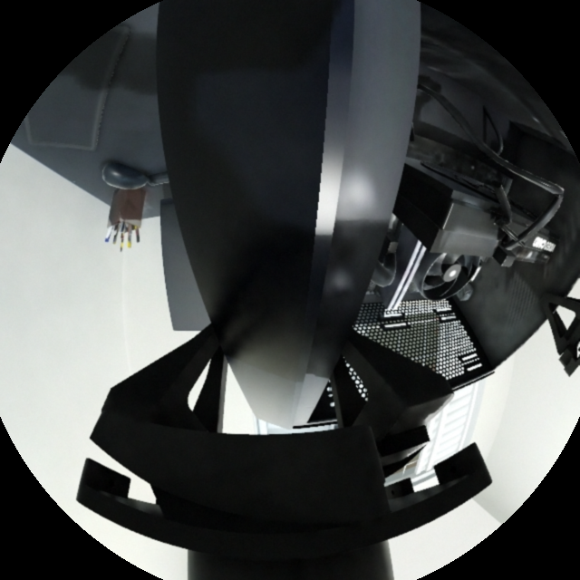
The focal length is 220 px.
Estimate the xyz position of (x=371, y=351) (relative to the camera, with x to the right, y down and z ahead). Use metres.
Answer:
(0.028, 0.021, 0.069)

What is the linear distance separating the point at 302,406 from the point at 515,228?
218 mm

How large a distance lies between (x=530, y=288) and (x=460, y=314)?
16.1cm

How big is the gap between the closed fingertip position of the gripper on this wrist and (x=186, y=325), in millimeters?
449

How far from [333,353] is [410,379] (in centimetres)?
4.0

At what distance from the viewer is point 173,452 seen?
33mm

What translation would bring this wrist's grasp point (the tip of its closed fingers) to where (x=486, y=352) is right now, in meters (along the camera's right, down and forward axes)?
(0.341, 0.089, 0.134)

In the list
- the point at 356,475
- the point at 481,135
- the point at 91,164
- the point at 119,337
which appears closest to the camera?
the point at 356,475

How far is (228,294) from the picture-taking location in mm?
67

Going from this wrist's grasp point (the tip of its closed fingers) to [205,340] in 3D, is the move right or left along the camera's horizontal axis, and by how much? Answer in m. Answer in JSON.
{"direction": "left", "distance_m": 0.025}

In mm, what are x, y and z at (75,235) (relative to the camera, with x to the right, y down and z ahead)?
(-586, -150, 376)

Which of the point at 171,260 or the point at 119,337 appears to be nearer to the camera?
the point at 171,260

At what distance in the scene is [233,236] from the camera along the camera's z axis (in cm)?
5.0

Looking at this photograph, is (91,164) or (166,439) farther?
(91,164)

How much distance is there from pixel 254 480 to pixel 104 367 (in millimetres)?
756

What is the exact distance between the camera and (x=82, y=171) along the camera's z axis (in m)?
0.28

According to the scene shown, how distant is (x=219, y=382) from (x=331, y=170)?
0.10 meters

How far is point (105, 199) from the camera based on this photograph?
43.3 cm

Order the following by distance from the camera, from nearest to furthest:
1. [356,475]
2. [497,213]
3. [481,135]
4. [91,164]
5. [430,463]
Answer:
[356,475] → [497,213] → [481,135] → [91,164] → [430,463]

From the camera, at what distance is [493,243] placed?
11.4 centimetres

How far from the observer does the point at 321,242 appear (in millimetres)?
45

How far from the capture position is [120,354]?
22.54 inches

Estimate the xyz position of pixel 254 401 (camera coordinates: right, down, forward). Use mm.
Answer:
(-27, 85, 150)

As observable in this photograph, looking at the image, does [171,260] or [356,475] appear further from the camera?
[171,260]

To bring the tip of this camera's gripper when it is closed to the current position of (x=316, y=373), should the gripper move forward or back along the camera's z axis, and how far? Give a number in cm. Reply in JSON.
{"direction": "back", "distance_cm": 1.9}

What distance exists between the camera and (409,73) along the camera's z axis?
0.071ft

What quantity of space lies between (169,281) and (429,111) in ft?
1.82
